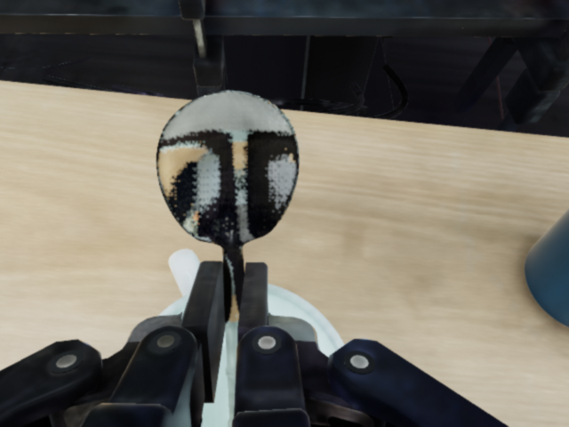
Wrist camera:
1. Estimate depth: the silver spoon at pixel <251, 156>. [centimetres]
It's about 11.3 cm away.
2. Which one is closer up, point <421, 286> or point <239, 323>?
Point <239, 323> is closer to the camera.
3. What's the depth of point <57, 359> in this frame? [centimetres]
About 8.4 cm.
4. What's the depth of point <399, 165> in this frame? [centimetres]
30.0 cm, roughly.
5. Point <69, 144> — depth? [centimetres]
Looks like 29.7 cm.
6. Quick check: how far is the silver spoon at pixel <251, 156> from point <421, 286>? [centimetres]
Approximately 18.0 cm.
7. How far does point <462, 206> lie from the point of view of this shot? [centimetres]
About 28.6 cm.
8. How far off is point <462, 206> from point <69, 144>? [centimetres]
It's about 26.7 cm.
